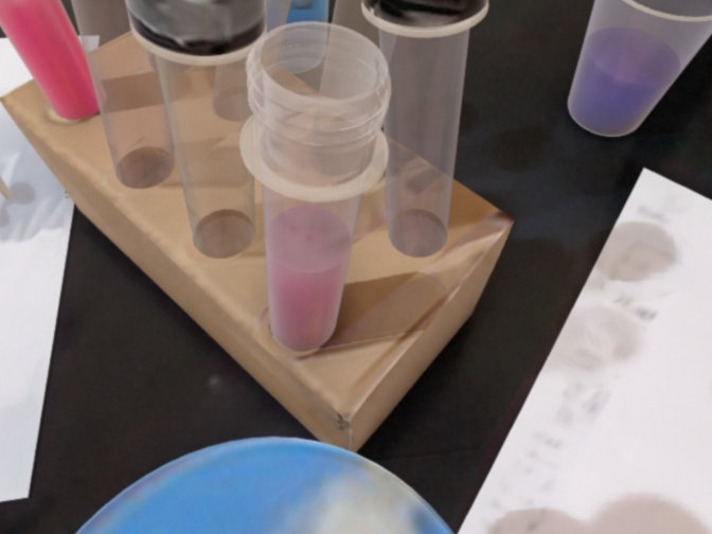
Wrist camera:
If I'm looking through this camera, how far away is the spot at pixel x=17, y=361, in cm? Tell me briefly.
The spot at pixel x=17, y=361 sits 24.8 cm from the camera.
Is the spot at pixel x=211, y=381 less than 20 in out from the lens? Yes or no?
yes
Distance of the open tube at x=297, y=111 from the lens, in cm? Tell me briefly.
The distance between the lens and the open tube at x=297, y=111 is 9.0 cm.
